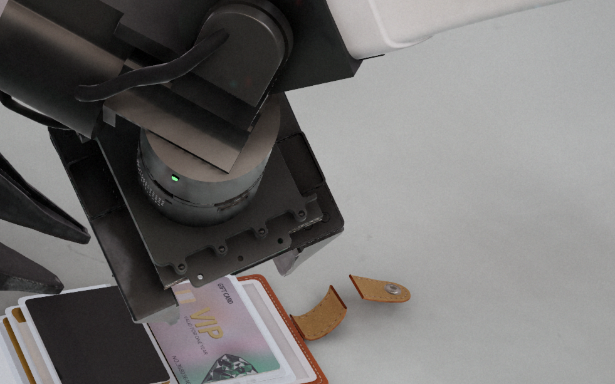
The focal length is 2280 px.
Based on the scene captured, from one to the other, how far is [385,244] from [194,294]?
0.130 metres

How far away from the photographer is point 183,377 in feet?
3.830

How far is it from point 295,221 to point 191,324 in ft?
0.586

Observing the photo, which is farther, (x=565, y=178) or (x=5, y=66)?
(x=565, y=178)

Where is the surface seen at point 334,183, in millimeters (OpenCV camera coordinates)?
(16, -5, 1349)

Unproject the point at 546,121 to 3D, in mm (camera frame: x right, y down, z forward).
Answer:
(149, -44, 1421)

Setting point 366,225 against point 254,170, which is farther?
point 366,225

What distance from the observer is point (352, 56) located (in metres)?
0.888

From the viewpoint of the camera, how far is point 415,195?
1.344 m

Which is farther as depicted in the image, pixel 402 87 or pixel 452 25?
pixel 402 87

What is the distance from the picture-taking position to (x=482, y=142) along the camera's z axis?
1.397m

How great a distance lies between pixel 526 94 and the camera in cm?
144.8

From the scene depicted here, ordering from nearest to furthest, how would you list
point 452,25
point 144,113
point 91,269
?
1. point 452,25
2. point 144,113
3. point 91,269

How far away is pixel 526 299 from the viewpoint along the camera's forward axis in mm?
1263

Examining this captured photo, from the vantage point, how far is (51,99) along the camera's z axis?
0.943 metres

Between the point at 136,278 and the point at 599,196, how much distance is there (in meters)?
0.396

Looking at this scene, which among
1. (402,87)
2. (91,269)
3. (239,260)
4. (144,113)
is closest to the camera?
(144,113)

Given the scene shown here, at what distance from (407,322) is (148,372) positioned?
15.8 cm

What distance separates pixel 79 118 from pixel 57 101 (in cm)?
1.1

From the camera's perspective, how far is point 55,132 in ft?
3.469

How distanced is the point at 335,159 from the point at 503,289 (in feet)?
0.511

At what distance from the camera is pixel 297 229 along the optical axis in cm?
105.0

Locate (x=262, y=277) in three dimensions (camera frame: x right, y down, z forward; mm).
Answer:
(-25, 47, 1259)
